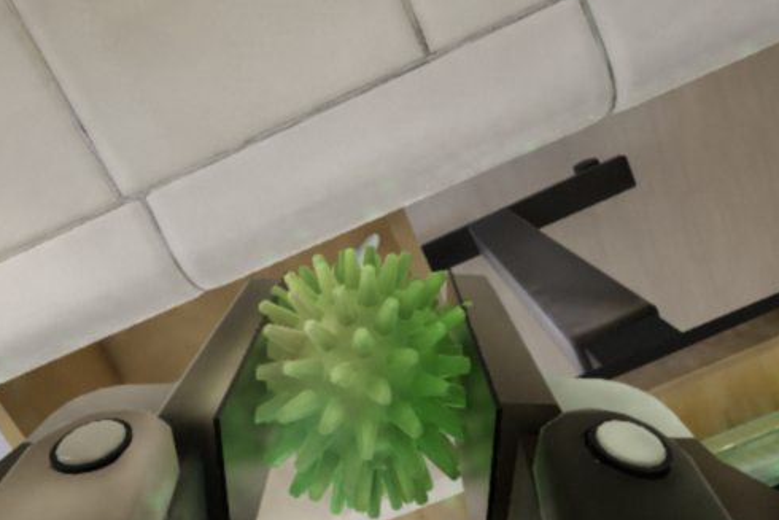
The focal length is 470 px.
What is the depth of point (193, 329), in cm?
37.4
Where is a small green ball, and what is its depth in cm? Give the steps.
Pixel: (353, 355)
Opposite edges: (356, 511), (369, 244)
Size in pixels = √((369 − 356)² + (511 − 244)²) = 267 px
Real size ≈ 3.5 cm
Depth = focal length × real size / size in pixels = 470 × 3.5 / 267 = 6.2 cm
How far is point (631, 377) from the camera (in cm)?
37.3
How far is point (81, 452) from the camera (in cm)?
3.5
